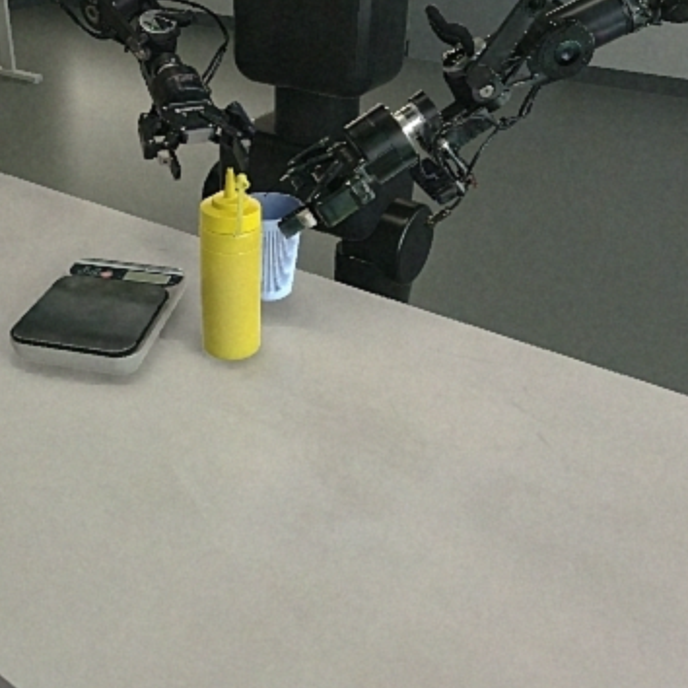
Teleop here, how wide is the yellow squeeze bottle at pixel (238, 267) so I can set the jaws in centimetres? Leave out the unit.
6.1
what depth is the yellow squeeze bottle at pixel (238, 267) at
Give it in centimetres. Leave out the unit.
80.6
